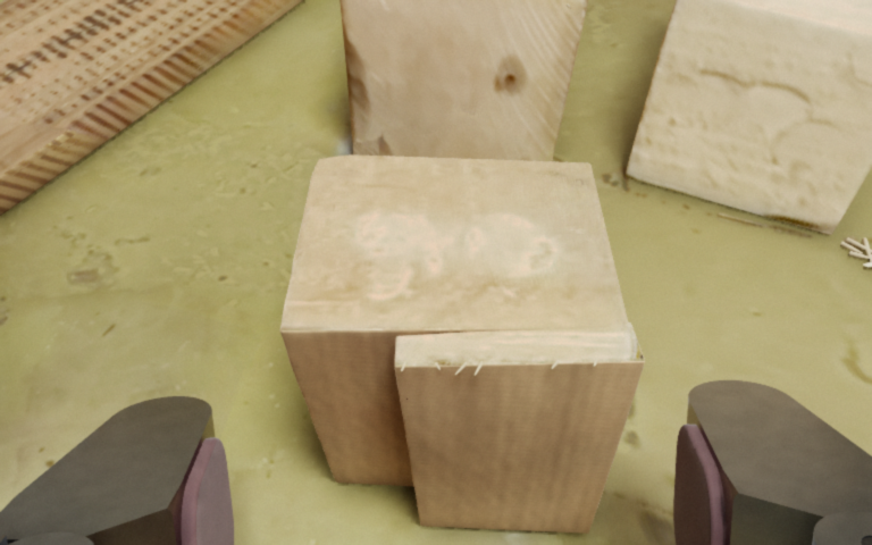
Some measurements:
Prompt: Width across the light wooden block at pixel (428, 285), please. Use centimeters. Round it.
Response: 8 cm.

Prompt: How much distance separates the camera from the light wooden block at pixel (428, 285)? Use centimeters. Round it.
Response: 18 cm.

